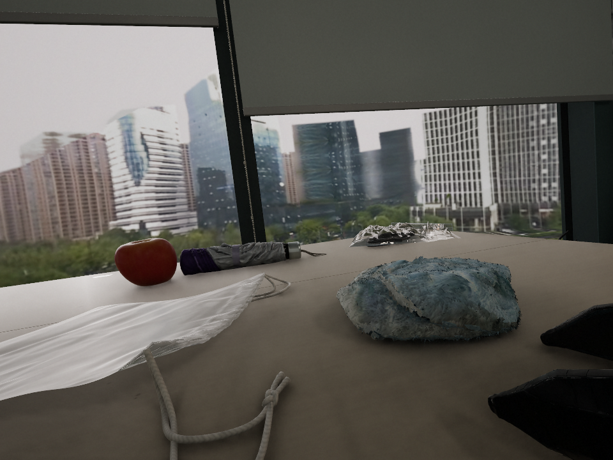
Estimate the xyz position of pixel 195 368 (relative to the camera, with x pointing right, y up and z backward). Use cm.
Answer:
(-7.6, -9.7, -20.5)

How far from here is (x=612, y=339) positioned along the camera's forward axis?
14.4cm

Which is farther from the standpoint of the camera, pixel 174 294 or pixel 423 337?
pixel 174 294

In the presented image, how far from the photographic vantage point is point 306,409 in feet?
0.48

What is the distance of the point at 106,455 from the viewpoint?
0.449 feet

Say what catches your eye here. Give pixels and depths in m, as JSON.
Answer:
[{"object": "clear plastic bag", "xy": [427, 234], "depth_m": 0.637}, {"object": "blue towel", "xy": [392, 298], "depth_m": 0.210}]

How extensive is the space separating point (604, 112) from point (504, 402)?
1.81m

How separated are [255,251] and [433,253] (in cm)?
33.1

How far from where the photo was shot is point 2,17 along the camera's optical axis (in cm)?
85.2

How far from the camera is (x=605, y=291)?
0.787ft

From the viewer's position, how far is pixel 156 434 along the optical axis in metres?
0.15

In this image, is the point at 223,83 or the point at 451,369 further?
the point at 223,83

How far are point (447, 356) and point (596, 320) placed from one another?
81 millimetres

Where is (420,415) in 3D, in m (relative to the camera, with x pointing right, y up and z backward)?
(0.054, -0.087, -0.132)

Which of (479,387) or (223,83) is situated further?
(223,83)

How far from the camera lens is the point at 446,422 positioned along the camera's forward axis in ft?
0.41

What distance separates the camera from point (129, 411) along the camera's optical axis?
0.17 m

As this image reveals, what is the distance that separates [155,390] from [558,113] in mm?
1942
